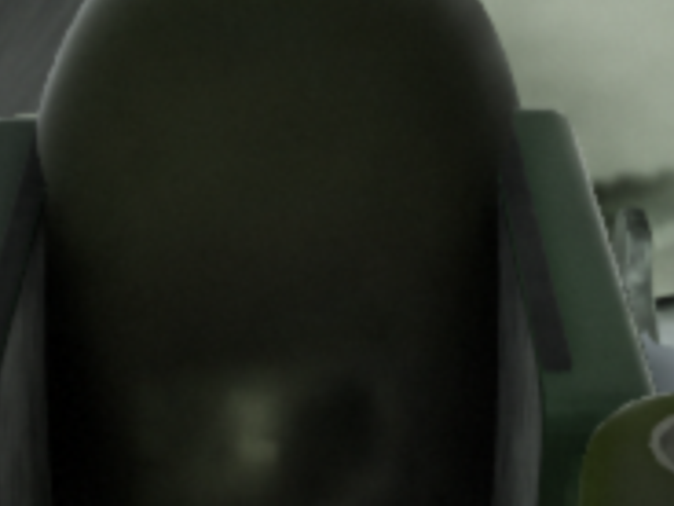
camera-to-surface at 598,467 distance (inches):
3
the surface at 97,331 distance to camera (inches):
4
camera range to the surface at 195,152 (inches):
4
the surface at 38,218 distance to camera (inches):
4
range to the surface at 184,111 (inches):
4
